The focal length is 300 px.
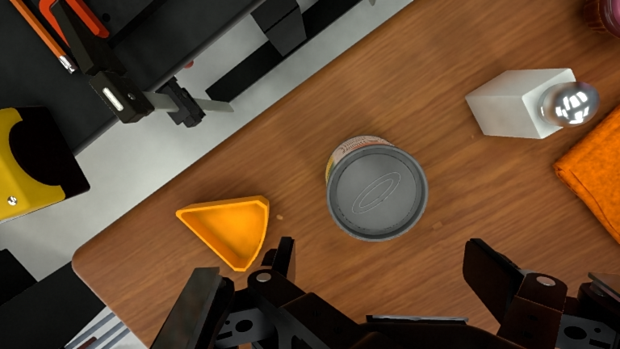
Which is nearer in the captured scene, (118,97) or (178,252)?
(118,97)

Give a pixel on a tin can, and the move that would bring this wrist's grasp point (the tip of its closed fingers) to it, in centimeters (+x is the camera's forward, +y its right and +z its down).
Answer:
[345, 144], offset (5.6, -1.0, -6.2)

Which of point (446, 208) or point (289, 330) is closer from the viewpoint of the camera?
point (289, 330)

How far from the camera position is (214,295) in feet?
0.334

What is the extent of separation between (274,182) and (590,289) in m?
0.196

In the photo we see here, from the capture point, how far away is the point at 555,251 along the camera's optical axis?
25.7 cm

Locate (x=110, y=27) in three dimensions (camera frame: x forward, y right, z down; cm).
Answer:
(23.1, -15.2, -11.2)

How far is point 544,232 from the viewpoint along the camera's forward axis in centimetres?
25.4

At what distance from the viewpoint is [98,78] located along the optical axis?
8.10 inches

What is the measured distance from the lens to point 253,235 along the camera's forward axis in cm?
25.8

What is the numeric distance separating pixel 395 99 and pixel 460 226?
120 millimetres

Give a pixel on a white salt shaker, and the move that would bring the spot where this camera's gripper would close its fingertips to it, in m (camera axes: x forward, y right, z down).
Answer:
[500,105], offset (0.022, 0.085, -0.084)

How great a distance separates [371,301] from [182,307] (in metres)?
0.217

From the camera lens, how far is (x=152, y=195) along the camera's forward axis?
26.3cm

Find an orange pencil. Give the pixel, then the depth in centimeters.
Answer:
[27, 15], 23.6 centimeters

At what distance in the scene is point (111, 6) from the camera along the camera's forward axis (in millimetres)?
227

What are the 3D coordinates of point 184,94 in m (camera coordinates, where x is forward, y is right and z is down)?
(0.316, -0.130, -0.083)

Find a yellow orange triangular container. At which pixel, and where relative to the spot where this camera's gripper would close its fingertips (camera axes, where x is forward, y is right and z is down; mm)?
(239, 243), offset (89, -97, 20)

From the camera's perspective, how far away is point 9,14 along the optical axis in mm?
243

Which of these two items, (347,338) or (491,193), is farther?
(491,193)

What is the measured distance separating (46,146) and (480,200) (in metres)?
0.355
